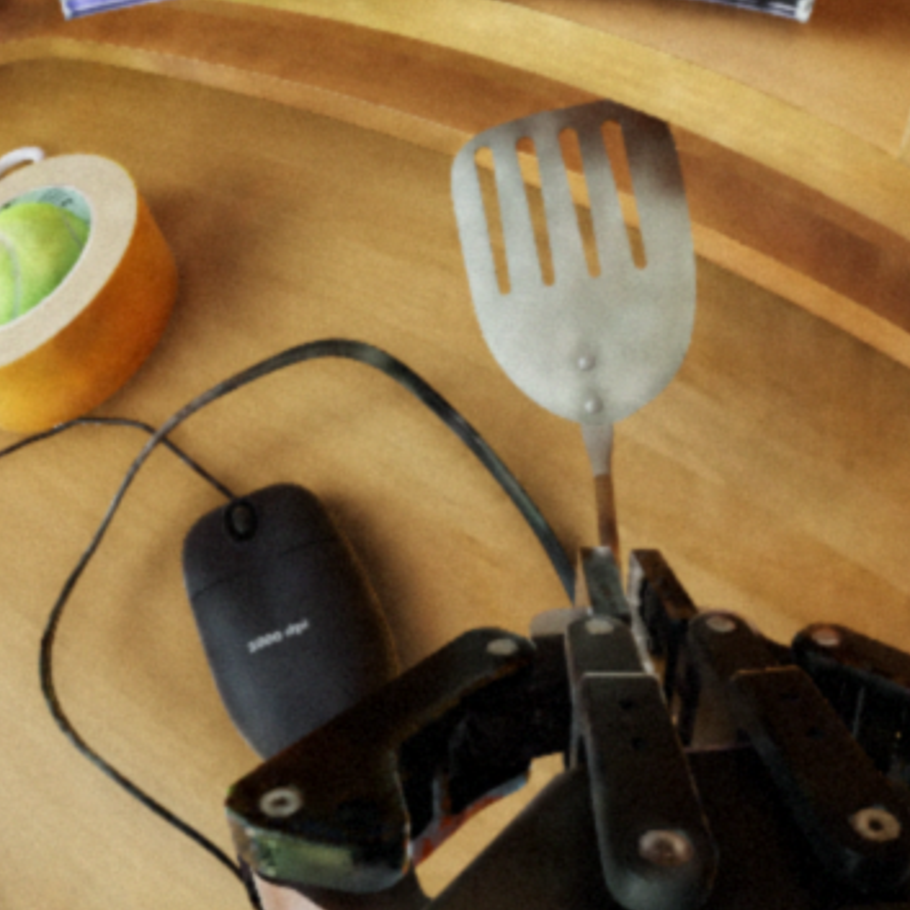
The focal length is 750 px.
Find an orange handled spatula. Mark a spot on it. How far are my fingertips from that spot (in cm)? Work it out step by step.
Where the fingertips would meet: at (614, 588), depth ~ 17.3 cm
Orange handled spatula: at (596, 346), depth ~ 18.6 cm
Forward = object depth - fingertip depth = 18.6 - 17.3 = 1.3 cm
Right of the fingertips ~ -0.2 cm
Down from the fingertips ~ -6.1 cm
Total distance = sqrt(forward**2 + right**2 + down**2) = sqrt(1.3**2 + (-0.2)**2 + (-6.1)**2) = 6.2 cm
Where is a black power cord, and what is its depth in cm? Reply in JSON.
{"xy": [398, 372], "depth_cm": 25.1}
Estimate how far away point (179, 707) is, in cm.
24.4
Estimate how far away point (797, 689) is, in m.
0.10
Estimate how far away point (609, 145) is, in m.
0.30
